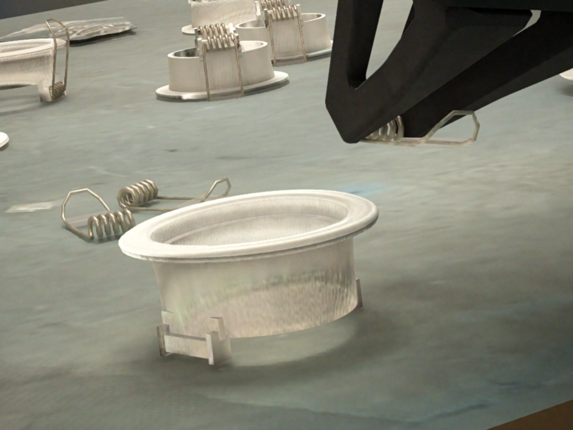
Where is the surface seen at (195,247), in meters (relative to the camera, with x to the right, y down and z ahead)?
(-0.020, 0.007, 0.378)

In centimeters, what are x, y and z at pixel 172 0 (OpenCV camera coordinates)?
(-8.5, -16.0, 128.7)

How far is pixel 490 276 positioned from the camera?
0.431 m

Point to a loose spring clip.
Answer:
[374,138]

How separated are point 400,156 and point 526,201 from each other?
0.097m

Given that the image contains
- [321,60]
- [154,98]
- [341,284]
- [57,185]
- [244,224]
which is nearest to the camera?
[341,284]

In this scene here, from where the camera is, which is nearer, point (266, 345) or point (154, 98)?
point (266, 345)

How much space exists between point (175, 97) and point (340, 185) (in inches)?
9.34

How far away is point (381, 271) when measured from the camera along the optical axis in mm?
450

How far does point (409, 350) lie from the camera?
15.01 inches

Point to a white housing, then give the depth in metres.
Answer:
[242, 280], 0.379 metres

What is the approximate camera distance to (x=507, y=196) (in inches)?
20.31

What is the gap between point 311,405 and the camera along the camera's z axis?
13.91 inches

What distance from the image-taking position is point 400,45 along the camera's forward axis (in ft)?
1.294

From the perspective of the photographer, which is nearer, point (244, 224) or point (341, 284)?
point (341, 284)

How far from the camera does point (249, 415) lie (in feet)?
1.155

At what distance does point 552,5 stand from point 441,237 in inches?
4.63

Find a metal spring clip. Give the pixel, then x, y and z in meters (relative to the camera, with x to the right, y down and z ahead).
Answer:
(129,191), at (-0.051, -0.008, 0.562)

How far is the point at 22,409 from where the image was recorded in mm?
375

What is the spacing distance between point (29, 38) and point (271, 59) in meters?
0.274
